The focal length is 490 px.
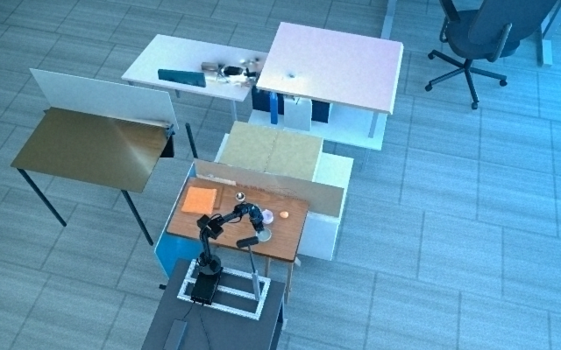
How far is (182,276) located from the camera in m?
2.277

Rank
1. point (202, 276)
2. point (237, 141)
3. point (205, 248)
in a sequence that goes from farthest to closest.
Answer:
point (237, 141) > point (202, 276) > point (205, 248)

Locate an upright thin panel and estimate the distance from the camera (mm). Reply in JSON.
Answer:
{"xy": [229, 174], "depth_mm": 2444}

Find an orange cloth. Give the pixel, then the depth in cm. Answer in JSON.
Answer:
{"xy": [194, 201], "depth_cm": 245.3}

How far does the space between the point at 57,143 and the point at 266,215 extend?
124.7 cm

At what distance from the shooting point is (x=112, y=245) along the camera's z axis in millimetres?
3103

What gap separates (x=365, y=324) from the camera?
9.224ft

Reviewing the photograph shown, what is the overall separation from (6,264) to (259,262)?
1.561 m

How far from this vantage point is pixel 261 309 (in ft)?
7.133

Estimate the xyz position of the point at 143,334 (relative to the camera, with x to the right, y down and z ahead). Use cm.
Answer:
(-77.9, 90.9, 279.0)

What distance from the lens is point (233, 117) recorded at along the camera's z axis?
3.156 metres

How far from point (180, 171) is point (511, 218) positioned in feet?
7.305

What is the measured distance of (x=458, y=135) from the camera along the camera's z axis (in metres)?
3.567

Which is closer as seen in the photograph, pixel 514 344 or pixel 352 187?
pixel 514 344

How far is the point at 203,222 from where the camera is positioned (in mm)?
1973

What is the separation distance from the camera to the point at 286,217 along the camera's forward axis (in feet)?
7.840

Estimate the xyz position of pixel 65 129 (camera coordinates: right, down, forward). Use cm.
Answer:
(-120.6, -25.3, 275.3)

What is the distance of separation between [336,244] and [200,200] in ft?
3.385

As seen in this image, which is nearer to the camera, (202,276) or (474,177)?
(202,276)
